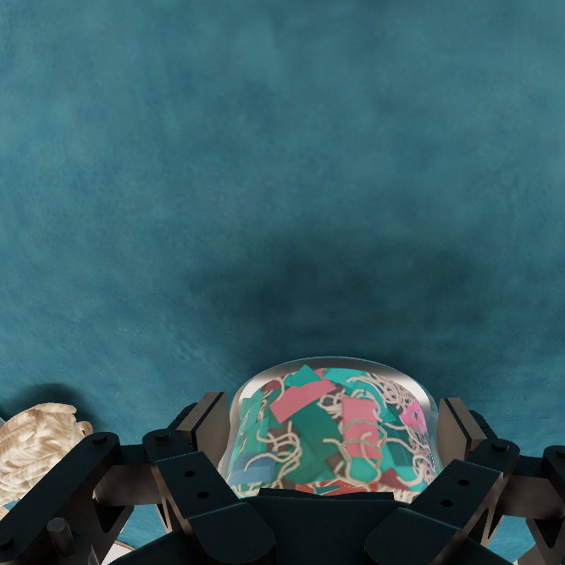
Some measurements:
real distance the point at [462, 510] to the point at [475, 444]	5 cm
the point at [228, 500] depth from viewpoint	7 cm
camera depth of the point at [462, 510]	6 cm
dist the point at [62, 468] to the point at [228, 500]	5 cm
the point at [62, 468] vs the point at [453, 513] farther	the point at [62, 468]
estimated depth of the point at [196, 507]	7 cm
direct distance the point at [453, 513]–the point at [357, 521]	2 cm
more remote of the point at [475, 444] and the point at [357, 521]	the point at [475, 444]
